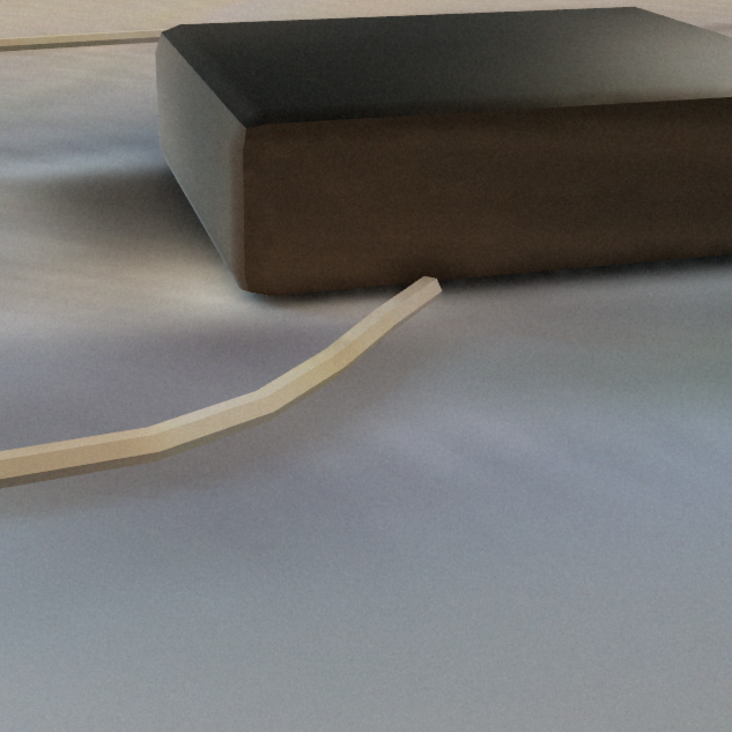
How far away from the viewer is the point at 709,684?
10.9cm

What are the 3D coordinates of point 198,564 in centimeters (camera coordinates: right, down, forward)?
(-1.6, 2.0, 12.2)

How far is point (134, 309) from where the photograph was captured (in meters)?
0.18

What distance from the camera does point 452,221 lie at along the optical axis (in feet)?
0.61

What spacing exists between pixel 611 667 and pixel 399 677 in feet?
0.06

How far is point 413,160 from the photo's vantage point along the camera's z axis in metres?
0.18

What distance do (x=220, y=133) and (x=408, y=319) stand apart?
0.04 metres

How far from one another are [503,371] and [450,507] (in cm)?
3.6

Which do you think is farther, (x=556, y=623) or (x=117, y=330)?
(x=117, y=330)

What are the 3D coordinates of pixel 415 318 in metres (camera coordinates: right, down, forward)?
(0.007, -0.007, 0.180)

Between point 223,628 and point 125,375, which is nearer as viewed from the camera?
point 223,628

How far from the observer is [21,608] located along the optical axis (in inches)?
4.51

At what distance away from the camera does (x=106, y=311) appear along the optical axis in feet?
0.59

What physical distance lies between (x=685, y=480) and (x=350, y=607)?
0.147 ft

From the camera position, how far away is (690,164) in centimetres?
19.4

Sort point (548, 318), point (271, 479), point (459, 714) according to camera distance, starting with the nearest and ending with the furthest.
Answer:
point (459, 714), point (271, 479), point (548, 318)

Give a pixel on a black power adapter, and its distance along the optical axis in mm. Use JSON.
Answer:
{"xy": [392, 182], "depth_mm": 180}

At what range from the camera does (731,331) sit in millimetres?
179
